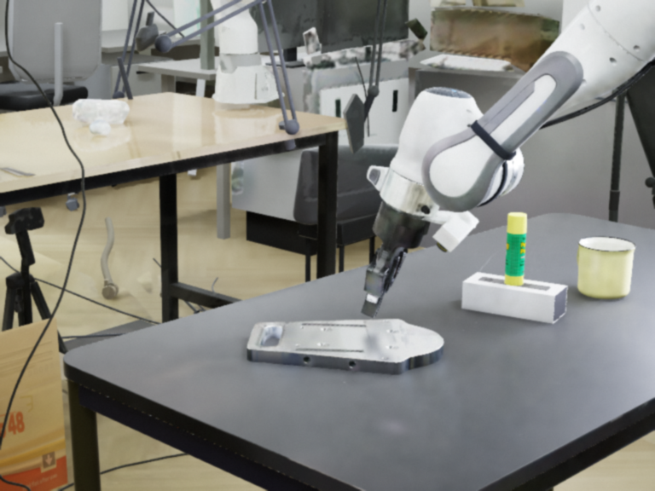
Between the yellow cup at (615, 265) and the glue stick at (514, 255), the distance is 20 centimetres.
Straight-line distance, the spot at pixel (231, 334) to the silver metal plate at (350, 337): 19 centimetres.
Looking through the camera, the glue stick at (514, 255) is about 197 centimetres away.
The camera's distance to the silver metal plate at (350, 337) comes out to 181 centimetres.
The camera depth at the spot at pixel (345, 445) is 149 centimetres.
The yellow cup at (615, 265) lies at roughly 205 centimetres from the camera.
